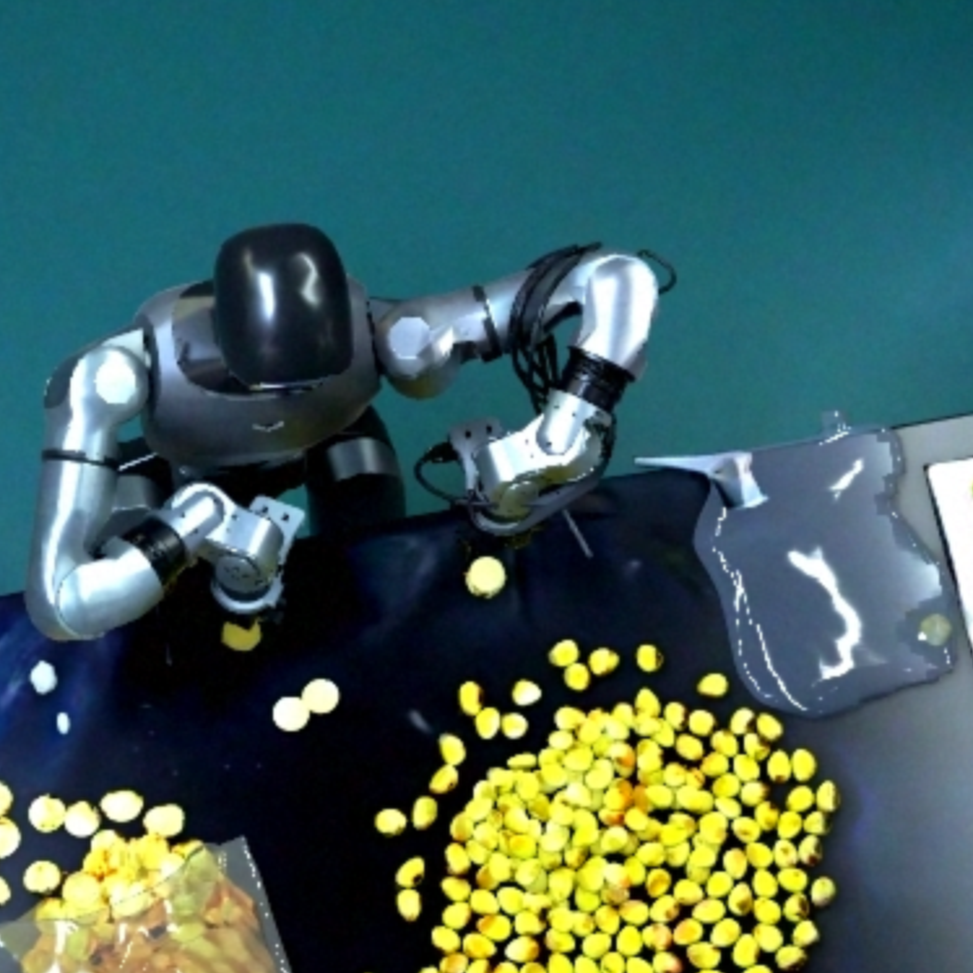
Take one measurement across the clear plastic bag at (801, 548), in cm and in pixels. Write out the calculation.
Actual size: about 27.3 cm
Endpoints: (764, 445), (859, 704)
Apparent size = sqrt((859 - 764)^2 + (704 - 445)^2) = 276 px
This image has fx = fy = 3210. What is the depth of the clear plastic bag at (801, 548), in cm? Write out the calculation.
Depth = focal length * actual size / apparent size = 3210 * 27.3 / 276 = 317.5 cm
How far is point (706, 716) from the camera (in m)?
2.961
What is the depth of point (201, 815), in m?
2.905
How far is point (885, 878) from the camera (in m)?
2.918
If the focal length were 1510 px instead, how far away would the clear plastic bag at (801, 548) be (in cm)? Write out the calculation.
Depth = focal length * actual size / apparent size = 1510 * 27.3 / 276 = 149.4 cm
